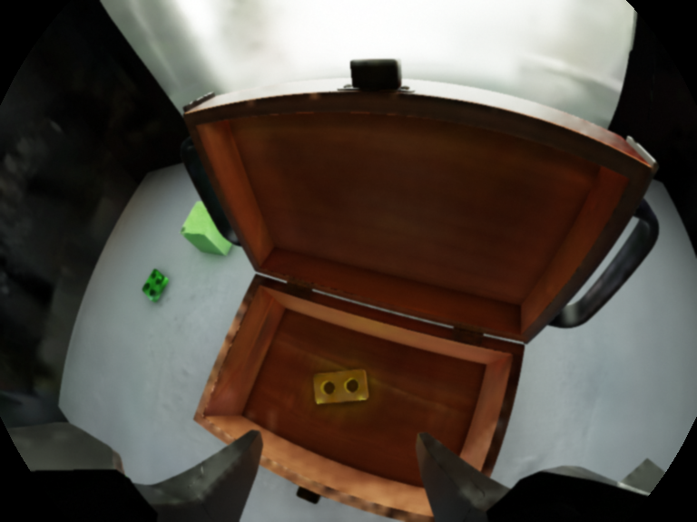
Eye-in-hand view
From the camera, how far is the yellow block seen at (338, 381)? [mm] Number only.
206
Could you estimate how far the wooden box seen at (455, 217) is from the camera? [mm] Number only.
130
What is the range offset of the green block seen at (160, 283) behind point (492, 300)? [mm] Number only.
142
